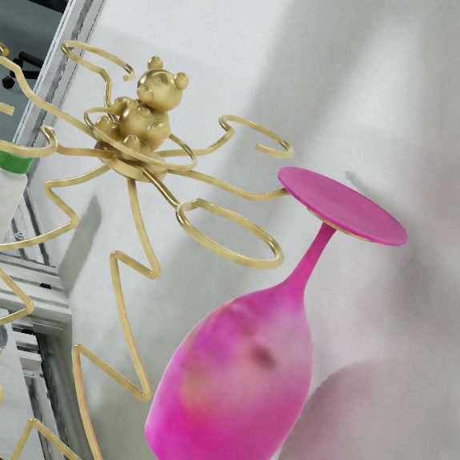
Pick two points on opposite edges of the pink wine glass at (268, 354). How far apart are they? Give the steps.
Real span: about 6.6 cm
Endpoints: (200, 320), (312, 376)
Span in pixels = sqrt((312 - 200)^2 + (376 - 320)^2) = 125 px
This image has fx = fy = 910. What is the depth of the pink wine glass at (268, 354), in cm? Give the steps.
Depth = focal length * real span / span in pixels = 910 * 6.6 / 125 = 48.0 cm
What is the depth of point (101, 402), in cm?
79.2
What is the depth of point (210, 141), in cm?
73.0
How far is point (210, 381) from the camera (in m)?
0.47
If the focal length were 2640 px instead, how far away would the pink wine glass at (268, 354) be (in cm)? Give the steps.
Depth = focal length * real span / span in pixels = 2640 * 6.6 / 125 = 139.4 cm
